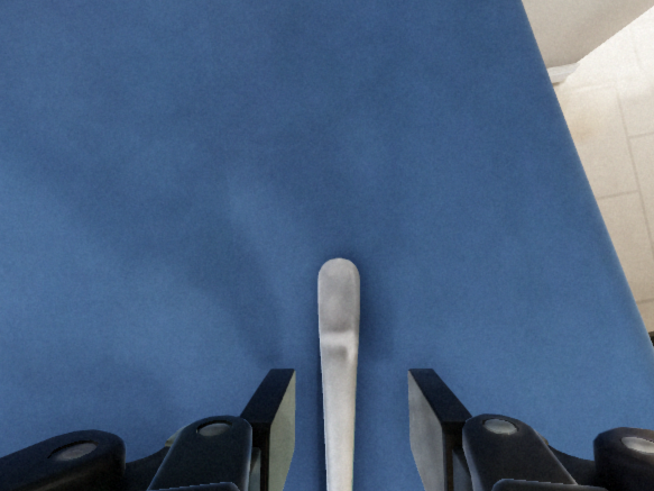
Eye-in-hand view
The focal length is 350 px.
the silver spoon at column 338, row 438 from gripper fingertips - 1.9 centimeters
the surface at column 279, row 234 from gripper fingertips - 5.7 centimeters
the surface at column 268, row 197 from gripper fingertips - 7.0 centimeters
the surface at column 361, row 429 from gripper fingertips - 2.6 centimeters
